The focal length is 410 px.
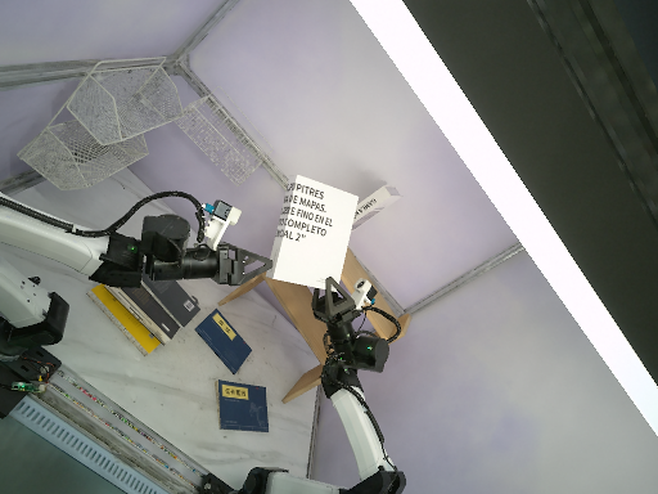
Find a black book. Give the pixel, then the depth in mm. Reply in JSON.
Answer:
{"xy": [138, 301], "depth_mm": 1047}

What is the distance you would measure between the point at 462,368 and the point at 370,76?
912mm

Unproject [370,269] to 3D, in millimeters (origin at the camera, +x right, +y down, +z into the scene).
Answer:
(157, 84, 1550)

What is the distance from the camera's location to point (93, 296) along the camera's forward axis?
99.8cm

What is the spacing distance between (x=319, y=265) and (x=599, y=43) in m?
0.672

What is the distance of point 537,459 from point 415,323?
684 millimetres

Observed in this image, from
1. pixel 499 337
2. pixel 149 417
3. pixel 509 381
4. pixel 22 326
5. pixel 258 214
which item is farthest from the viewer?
pixel 258 214

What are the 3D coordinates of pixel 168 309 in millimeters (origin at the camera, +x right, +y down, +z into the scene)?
(-436, 170, 1127)

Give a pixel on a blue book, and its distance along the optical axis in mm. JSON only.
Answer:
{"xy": [237, 403], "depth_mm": 1168}

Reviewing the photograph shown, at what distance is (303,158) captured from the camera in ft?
4.519

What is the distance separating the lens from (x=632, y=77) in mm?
247

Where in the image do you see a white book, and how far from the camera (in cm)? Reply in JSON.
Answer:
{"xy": [311, 255], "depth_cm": 86.3}

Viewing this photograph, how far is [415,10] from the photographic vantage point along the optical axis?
258 mm

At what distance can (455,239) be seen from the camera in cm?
146.5

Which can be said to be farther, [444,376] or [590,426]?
[444,376]

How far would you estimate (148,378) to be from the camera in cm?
100.2

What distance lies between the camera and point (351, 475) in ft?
3.928

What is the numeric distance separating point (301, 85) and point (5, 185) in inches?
32.67

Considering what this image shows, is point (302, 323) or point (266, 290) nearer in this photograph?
point (302, 323)

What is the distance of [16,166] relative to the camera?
104.2 centimetres

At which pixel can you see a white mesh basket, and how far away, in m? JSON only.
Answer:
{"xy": [93, 115], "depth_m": 0.865}

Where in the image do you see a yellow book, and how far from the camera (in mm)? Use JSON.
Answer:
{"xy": [138, 337], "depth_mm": 1026}
